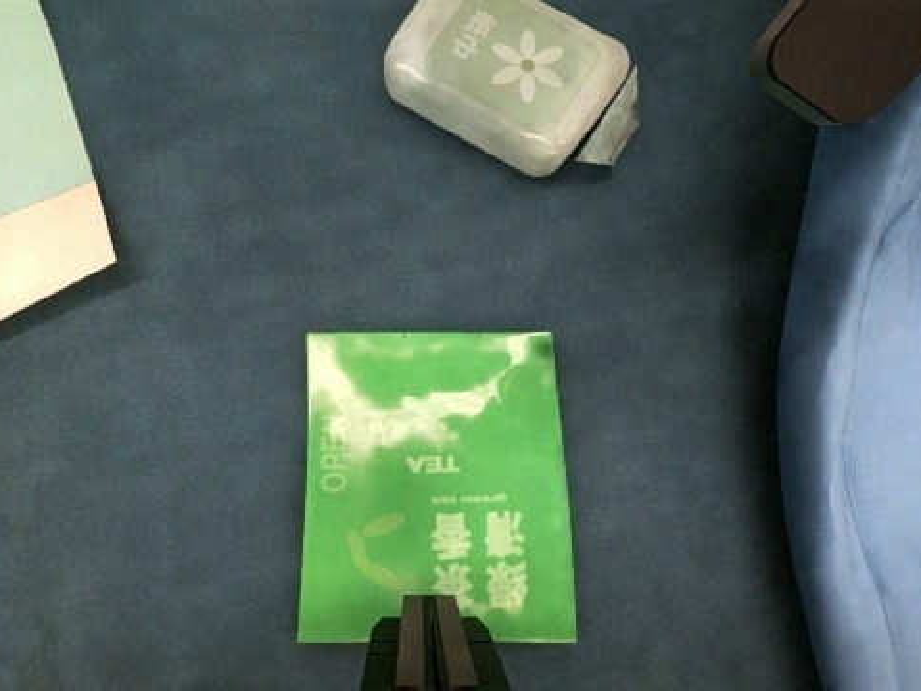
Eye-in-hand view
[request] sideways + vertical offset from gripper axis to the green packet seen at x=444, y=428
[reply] The alignment correction needed for the green packet seen at x=444, y=428 in the gripper's frame is 6 millimeters right and 52 millimeters up.
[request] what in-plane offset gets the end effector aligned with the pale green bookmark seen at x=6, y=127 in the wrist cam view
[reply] 160 millimeters left and 165 millimeters up, then it's aligned.
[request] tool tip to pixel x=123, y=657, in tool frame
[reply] Estimate: 97 millimeters left, 21 millimeters down and 34 millimeters forward.
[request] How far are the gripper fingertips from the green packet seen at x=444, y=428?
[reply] The fingertips are 58 millimeters from the green packet seen at x=444, y=428.
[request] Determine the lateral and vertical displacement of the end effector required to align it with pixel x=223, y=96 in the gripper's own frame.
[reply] Move 78 millimeters left and 179 millimeters up.
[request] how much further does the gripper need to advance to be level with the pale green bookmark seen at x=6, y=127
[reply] 33 millimeters from the fingertips.
